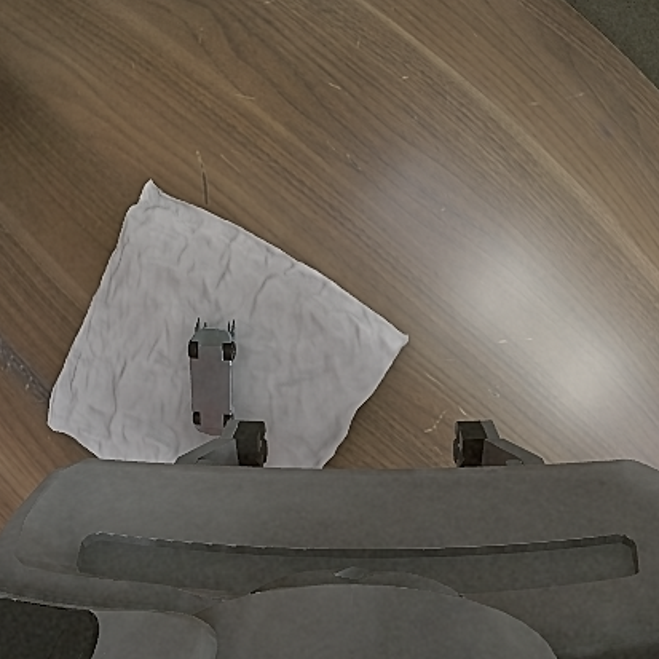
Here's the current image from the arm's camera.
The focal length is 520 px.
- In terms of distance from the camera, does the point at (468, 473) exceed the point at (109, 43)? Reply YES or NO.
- NO
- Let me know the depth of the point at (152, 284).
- 33.3 cm or so.
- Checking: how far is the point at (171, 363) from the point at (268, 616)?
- ~28.8 cm
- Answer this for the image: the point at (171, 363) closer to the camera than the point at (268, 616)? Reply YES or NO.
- NO
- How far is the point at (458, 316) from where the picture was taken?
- Approximately 32.8 cm.
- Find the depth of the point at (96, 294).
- That's 33.7 cm.
